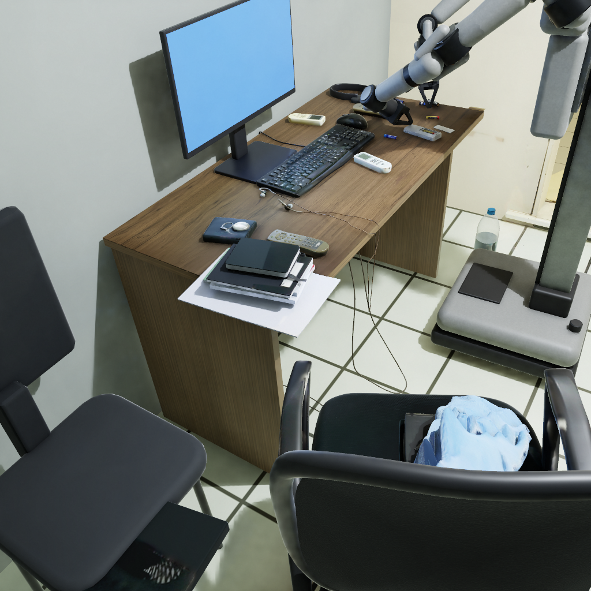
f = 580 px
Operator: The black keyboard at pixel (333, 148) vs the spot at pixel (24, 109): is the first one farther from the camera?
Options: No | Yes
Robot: Yes
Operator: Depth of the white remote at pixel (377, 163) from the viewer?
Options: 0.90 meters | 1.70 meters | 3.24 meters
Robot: 1.70 meters
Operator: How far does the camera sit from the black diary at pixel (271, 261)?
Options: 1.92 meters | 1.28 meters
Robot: 1.28 meters
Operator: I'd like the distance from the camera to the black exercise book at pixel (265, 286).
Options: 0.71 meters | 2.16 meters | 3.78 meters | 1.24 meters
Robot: 1.24 meters
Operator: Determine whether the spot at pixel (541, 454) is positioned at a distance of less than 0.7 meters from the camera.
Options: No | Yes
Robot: No
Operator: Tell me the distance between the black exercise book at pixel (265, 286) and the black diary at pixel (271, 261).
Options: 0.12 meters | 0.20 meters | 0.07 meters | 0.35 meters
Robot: 0.07 meters
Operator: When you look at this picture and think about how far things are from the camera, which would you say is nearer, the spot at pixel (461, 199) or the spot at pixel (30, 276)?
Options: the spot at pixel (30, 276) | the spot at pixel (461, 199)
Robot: the spot at pixel (30, 276)
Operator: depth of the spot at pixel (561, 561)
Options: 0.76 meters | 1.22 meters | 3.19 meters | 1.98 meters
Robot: 0.76 meters
